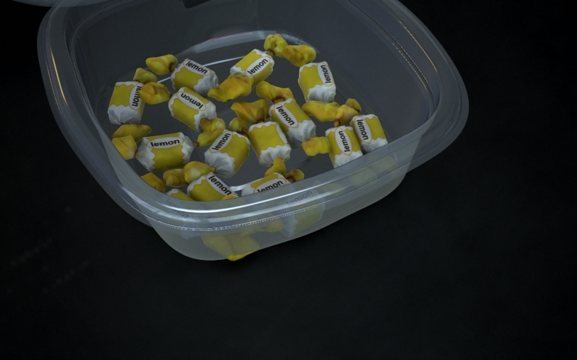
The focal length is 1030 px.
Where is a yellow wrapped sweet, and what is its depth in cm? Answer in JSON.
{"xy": [255, 70], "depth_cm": 51.5}
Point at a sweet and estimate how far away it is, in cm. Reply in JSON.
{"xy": [122, 104], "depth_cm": 49.4}
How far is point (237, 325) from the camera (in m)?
0.43
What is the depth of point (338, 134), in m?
0.49
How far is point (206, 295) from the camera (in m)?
0.44
